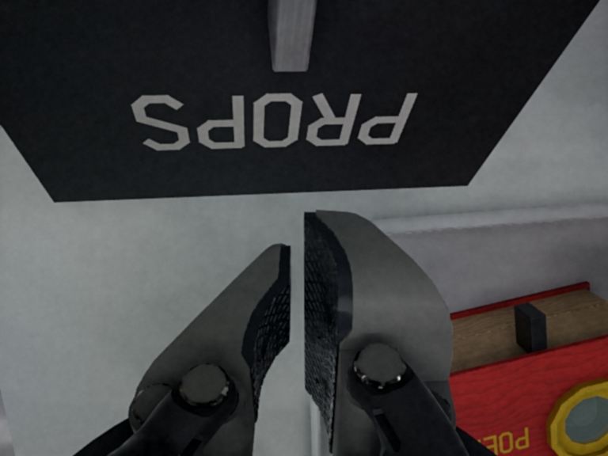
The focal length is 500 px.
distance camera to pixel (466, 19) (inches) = 6.3
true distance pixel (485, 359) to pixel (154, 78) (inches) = 10.4
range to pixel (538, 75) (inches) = 7.4
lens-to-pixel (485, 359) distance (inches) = 12.8
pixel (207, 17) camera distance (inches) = 5.9
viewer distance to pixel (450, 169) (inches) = 9.4
